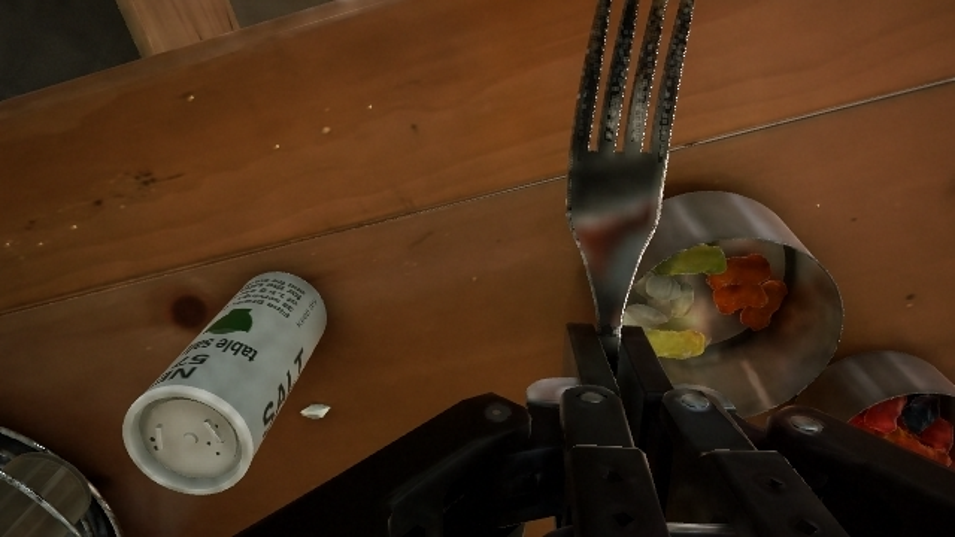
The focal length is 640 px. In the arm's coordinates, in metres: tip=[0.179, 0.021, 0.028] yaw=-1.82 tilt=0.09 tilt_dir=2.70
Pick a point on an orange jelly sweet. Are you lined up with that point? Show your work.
Orange jelly sweet: at (757, 316)
Spot straight below the gripper: (567, 223)
Error right in the picture ≈ 0.082 m
Error up in the picture ≈ -0.035 m
Picture right, in the arm's axes = (cos(yaw), sin(yaw)) = (cos(-1.82), sin(-1.82)) = (-0.247, -0.969)
Picture up, in the arm's axes = (-sin(yaw), cos(yaw)) = (0.969, -0.247)
Move = error right * picture right + error up * picture up = 0.082 * (-0.247, -0.969) + (-0.035) * (0.969, -0.247) = (-0.054, -0.071) m
New position = tip + move = (0.179, 0.021) + (-0.054, -0.071) = (0.125, -0.050) m
Distance to move = sqrt((-0.054)^2 + (-0.071)^2) = 0.089 m
Lined up (within 0.02 m)? 0.089 >= 0.02, so no
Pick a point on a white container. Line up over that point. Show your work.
White container: at (218, 440)
Spot straight below the gripper: (567, 223)
Error right in the picture ≈ -0.114 m
Error up in the picture ≈ -0.047 m
Picture right, in the arm's axes = (cos(yaw), sin(yaw)) = (cos(-1.82), sin(-1.82)) = (-0.247, -0.969)
Picture up, in the arm's axes = (-sin(yaw), cos(yaw)) = (0.969, -0.247)
Move = error right * picture right + error up * picture up = -0.114 * (-0.247, -0.969) + (-0.047) * (0.969, -0.247) = (-0.017, 0.122) m
New position = tip + move = (0.179, 0.021) + (-0.017, 0.122) = (0.162, 0.143) m
Distance to move = sqrt((-0.017)^2 + 0.122^2) = 0.123 m
Lined up to begin with (within 0.02 m)? 0.123 >= 0.02, so no
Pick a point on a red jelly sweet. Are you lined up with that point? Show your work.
Red jelly sweet: at (936, 436)
Spot straight below the gripper: (567, 223)
Error right in the picture ≈ 0.171 m
Error up in the picture ≈ -0.088 m
Picture right, in the arm's axes = (cos(yaw), sin(yaw)) = (cos(-1.82), sin(-1.82)) = (-0.247, -0.969)
Picture up, in the arm's axes = (-sin(yaw), cos(yaw)) = (0.969, -0.247)
Move = error right * picture right + error up * picture up = 0.171 * (-0.247, -0.969) + (-0.088) * (0.969, -0.247) = (-0.128, -0.144) m
New position = tip + move = (0.179, 0.021) + (-0.128, -0.144) = (0.051, -0.123) m
Distance to move = sqrt((-0.128)^2 + (-0.144)^2) = 0.193 m
Lined up (within 0.02 m)? 0.193 >= 0.02, so no
